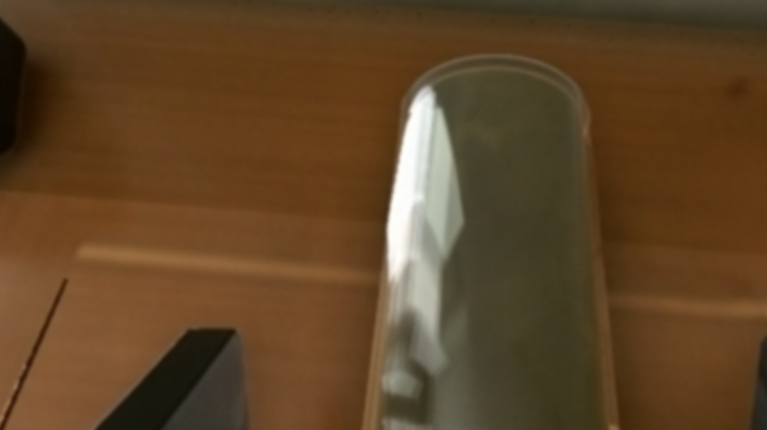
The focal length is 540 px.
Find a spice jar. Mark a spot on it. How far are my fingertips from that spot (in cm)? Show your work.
Where the fingertips would meet: at (494, 357), depth: about 8.9 cm
Spice jar: at (504, 186), depth: about 9.2 cm
Forward = object depth - fingertip depth = 9.2 - 8.9 = 0.3 cm
Right of the fingertips: about 0.2 cm
Down from the fingertips: about -2.8 cm
Total distance = sqrt(forward^2 + right^2 + down^2) = sqrt(0.3^2 + 0.2^2 + (-2.8)^2) = 2.8 cm
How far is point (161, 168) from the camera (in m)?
0.143
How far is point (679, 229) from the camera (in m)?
0.134
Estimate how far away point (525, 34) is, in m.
0.166
